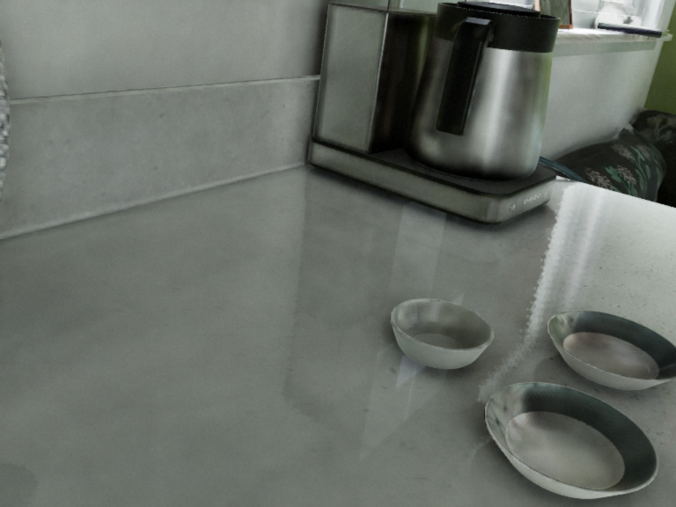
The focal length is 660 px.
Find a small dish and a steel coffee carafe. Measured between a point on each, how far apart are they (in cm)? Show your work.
Small dish: at (647, 363), depth ≈ 45.5 cm
Steel coffee carafe: at (463, 121), depth ≈ 65.3 cm
Offset across the image ≈ 22.4 cm
Depth offset = 65.3 − 45.5 = 19.8 cm
Straight-line distance = √(offset across the image² + depth offset²) = √(22.4² + 19.8²) = 29.9 cm
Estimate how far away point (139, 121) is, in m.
0.595
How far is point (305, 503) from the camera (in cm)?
30.6
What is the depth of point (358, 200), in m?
0.723
